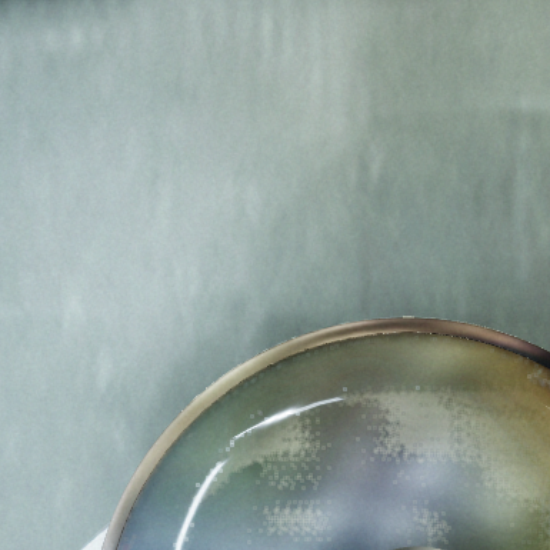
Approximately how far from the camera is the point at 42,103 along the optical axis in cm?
28.1

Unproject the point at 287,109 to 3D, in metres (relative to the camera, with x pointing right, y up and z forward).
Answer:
(0.003, 0.041, 0.278)

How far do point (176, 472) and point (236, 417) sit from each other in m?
0.01

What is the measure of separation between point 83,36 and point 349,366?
0.12m

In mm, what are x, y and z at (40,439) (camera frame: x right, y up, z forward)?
(-57, -40, 283)

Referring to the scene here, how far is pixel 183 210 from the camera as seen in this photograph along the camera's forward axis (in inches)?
11.02

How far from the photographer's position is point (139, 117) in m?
0.28

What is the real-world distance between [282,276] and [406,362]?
7.5 cm

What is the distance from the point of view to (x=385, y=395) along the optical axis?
0.21 metres

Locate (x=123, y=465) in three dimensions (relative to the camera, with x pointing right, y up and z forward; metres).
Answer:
(-0.037, -0.046, 0.282)

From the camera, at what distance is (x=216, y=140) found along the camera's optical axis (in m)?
0.28

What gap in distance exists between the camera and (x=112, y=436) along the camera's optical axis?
11.09 inches

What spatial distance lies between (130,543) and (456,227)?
0.11m

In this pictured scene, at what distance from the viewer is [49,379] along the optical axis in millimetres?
282

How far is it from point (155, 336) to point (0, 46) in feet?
0.27

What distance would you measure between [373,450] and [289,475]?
0.02 m

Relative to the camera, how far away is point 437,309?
278 mm

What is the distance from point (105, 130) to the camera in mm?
280
